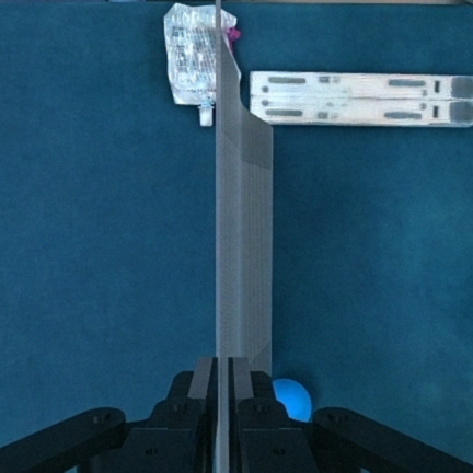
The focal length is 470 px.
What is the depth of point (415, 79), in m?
0.57
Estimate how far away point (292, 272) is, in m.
0.60
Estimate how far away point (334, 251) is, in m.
0.60
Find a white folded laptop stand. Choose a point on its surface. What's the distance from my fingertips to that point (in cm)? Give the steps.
Where the fingertips would meet: at (222, 393), depth: about 15.6 cm
White folded laptop stand: at (280, 89), depth: about 57.3 cm
Forward = object depth - fingertip depth = 57.3 - 15.6 = 41.7 cm
Right of the fingertips: about 6.3 cm
Down from the fingertips: about -23.1 cm
Straight-line distance = sqrt(forward^2 + right^2 + down^2) = sqrt(41.7^2 + 6.3^2 + (-23.1)^2) = 48.1 cm
